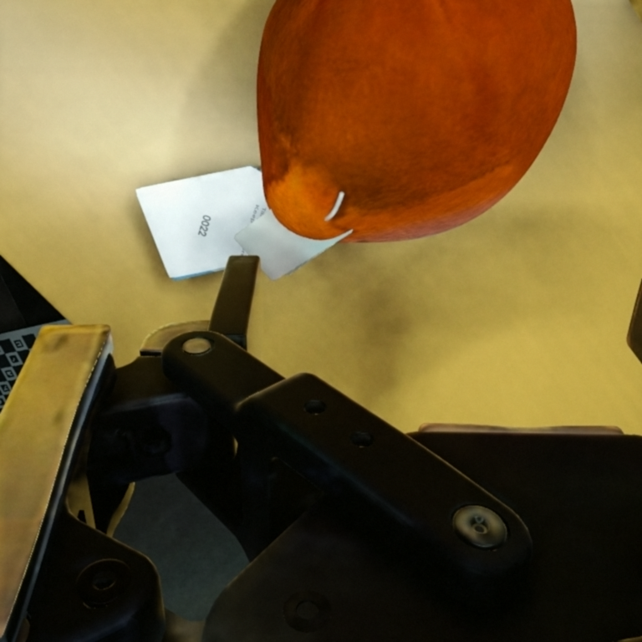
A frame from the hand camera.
[request] The distance from the gripper fingertips to the surface at (x=284, y=43) is what?
[reply] 2.6 in
[request] Am I to the right of the surface at (x=48, y=129), meaning I should slide left? Reply YES or NO.
[reply] YES
[request] How far do the arm's fingertips sit from the surface at (x=415, y=403)?
[reply] 3.4 in
[request] How far does the camera sit from the surface at (x=48, y=129)?
[reply] 8.2 in
